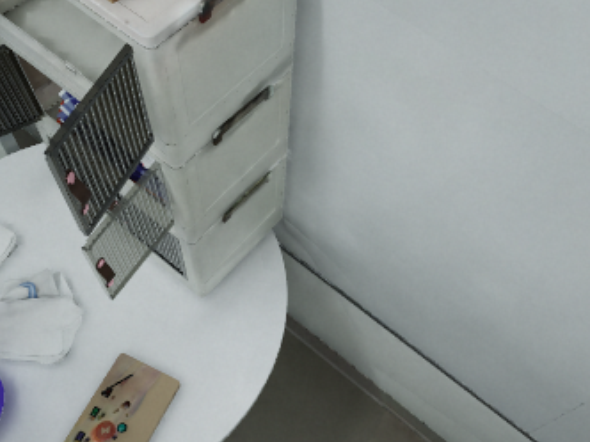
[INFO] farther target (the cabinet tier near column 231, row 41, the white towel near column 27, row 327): white towel
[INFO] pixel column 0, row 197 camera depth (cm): 158
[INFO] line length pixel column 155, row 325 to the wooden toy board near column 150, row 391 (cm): 16
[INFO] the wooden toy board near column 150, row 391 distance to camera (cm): 135
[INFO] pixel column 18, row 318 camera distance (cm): 137
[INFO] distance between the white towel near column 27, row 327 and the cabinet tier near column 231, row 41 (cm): 83
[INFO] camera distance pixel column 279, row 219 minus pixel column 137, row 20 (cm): 81
